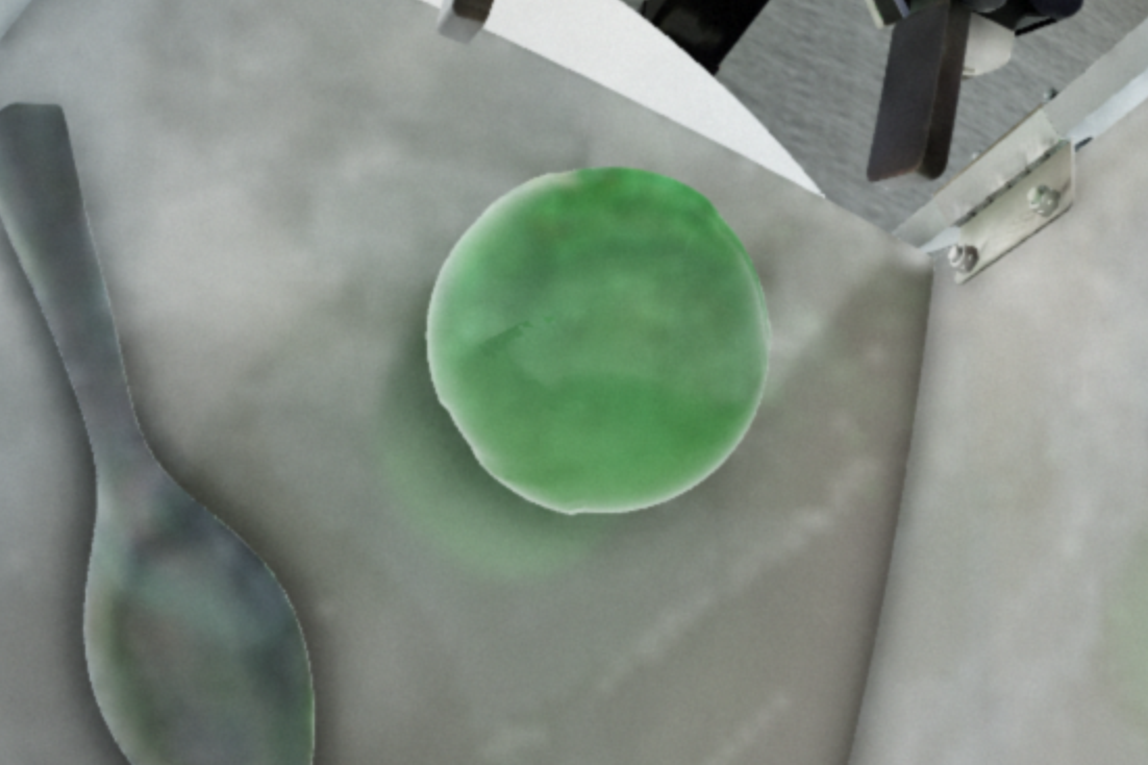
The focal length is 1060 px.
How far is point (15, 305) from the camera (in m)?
0.196
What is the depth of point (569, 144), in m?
0.252
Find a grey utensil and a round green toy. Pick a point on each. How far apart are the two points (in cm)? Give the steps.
Grey utensil: pixel (184, 651), depth ≈ 17.9 cm
Round green toy: pixel (663, 344), depth ≈ 17.0 cm
Offset in the image plane ≈ 10.0 cm
Depth offset = 17.9 − 17.0 = 0.9 cm
Straight-line distance = √(offset in the image plane² + depth offset²) = √(10.0² + 0.9²) = 10.0 cm
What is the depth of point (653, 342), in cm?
17.0
